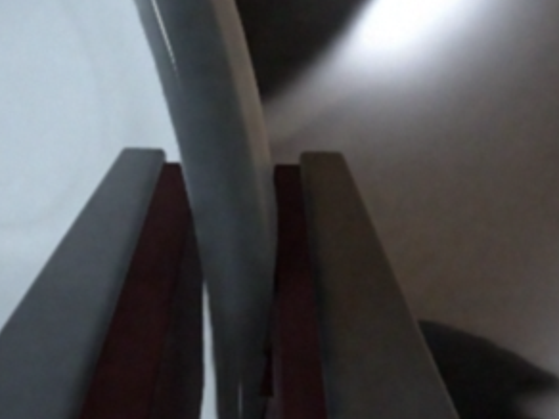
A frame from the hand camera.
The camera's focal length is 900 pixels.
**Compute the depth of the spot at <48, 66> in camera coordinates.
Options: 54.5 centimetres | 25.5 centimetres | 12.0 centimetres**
12.0 centimetres

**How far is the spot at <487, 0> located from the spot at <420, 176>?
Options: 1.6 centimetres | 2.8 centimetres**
2.8 centimetres

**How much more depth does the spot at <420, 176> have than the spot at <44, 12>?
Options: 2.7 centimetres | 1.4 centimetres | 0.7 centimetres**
2.7 centimetres

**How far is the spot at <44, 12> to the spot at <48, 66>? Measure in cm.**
0.7 centimetres

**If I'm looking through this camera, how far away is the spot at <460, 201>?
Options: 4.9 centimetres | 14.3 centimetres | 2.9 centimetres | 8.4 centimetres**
14.3 centimetres

